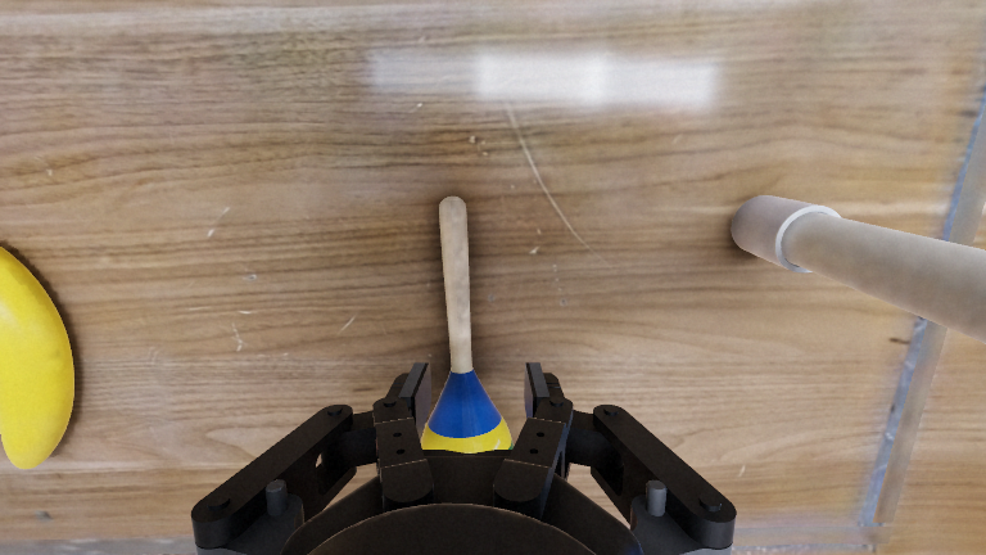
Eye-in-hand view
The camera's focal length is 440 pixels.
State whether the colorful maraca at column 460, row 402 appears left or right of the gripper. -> Left.
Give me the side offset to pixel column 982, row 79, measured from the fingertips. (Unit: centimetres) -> Right: 26.7 cm.
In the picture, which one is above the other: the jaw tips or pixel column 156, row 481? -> The jaw tips.
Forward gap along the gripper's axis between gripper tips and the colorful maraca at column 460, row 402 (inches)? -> Around 1.8 in.
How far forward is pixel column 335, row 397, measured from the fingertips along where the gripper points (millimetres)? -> Around 86 mm.
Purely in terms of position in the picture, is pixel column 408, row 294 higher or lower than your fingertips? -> Higher.
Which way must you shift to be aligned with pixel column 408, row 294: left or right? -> Left.
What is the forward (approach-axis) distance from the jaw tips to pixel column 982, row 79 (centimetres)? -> Around 6.2 cm.
